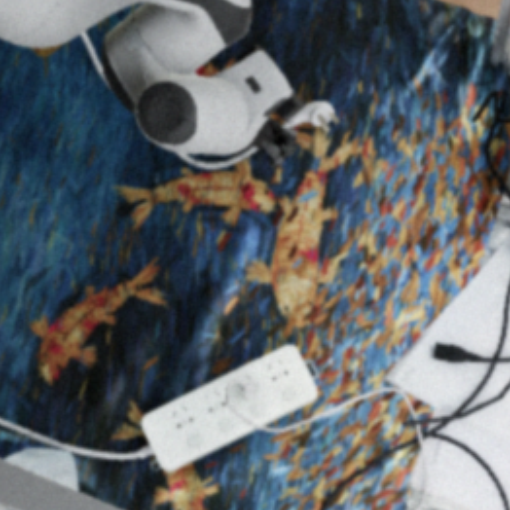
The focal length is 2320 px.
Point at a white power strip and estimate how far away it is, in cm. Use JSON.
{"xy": [296, 388], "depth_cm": 276.6}
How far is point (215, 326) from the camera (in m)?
2.816
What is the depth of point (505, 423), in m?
2.770
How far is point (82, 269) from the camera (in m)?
2.841
